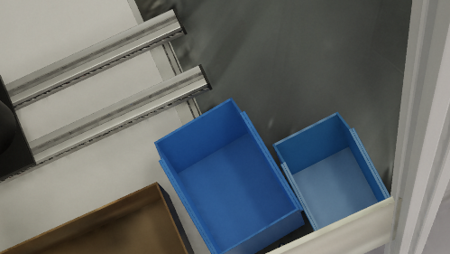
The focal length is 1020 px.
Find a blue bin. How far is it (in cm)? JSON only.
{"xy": [229, 220], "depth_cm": 137.4}
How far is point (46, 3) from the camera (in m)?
1.448
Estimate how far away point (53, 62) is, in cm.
143.1
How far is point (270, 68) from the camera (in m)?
1.412
